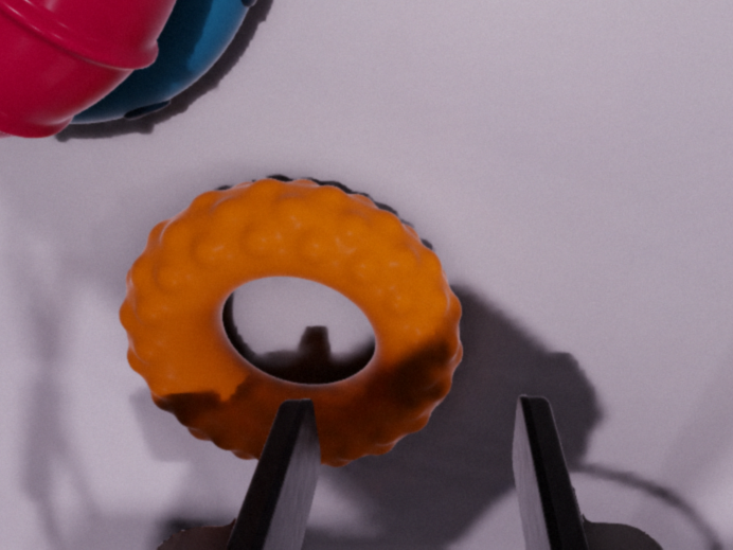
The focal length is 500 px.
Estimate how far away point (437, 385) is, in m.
0.131
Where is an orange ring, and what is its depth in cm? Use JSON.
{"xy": [245, 217], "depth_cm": 11.0}
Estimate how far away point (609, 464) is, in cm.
17.8
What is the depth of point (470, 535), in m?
0.196
